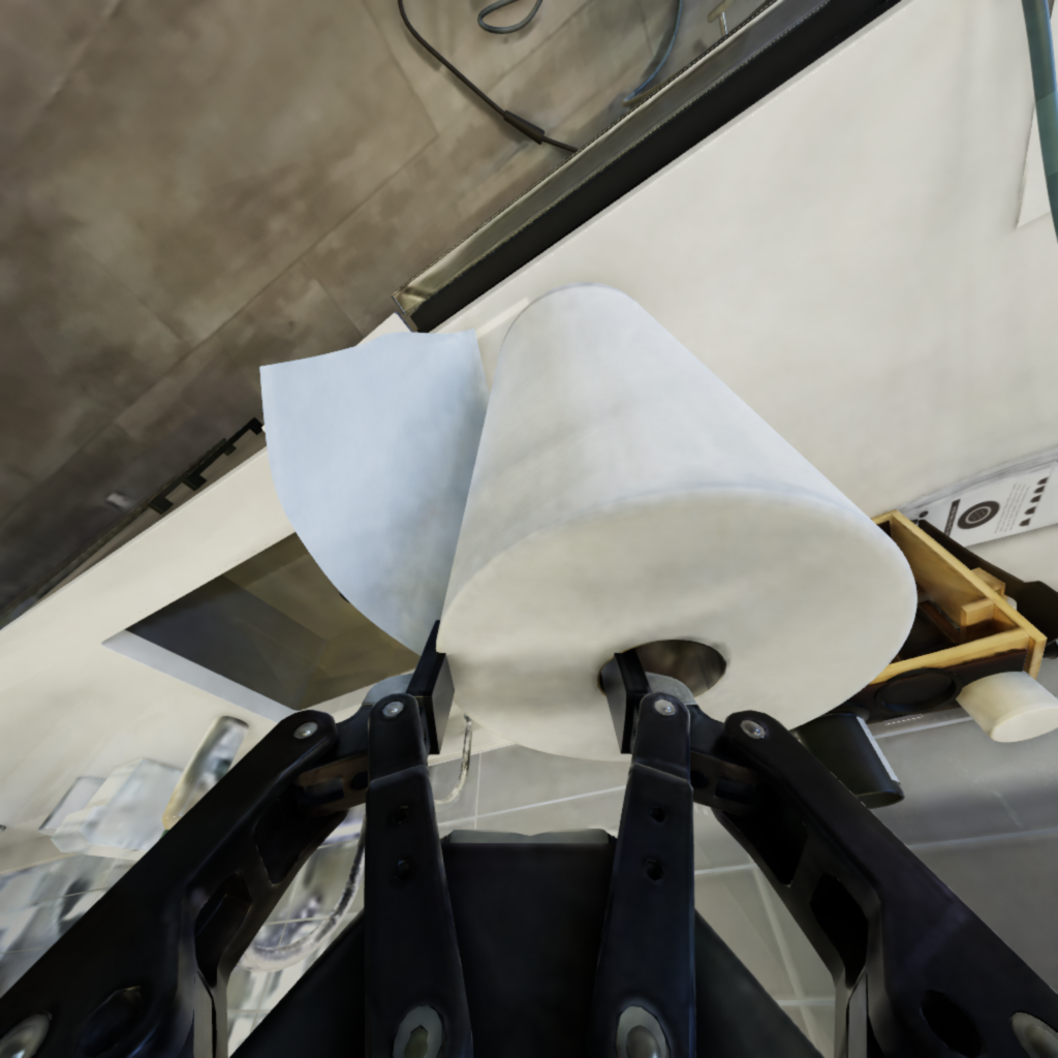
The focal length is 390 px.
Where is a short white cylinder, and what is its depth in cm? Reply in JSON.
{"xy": [1004, 693], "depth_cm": 38.5}
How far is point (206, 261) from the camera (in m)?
1.039
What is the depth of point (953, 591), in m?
0.460
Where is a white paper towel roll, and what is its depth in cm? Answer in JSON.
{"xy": [611, 477], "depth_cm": 9.3}
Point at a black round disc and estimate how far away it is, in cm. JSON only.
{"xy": [936, 699], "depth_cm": 42.2}
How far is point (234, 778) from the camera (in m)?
0.079
